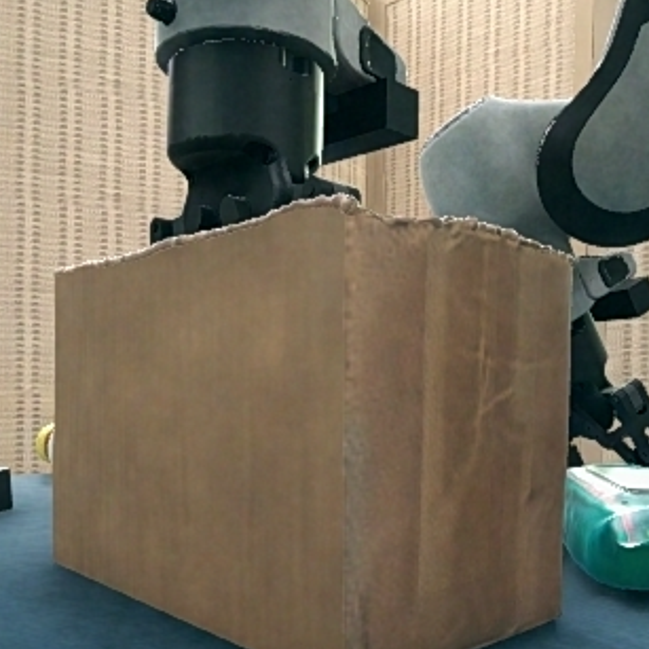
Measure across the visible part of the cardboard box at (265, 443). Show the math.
True span ≈ 24.8 cm
Opposite edges: (52, 443), (568, 443)
Apparent span = 568 - 52 = 516 px
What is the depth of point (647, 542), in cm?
34.5
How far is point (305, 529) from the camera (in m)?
0.25
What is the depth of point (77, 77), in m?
1.21
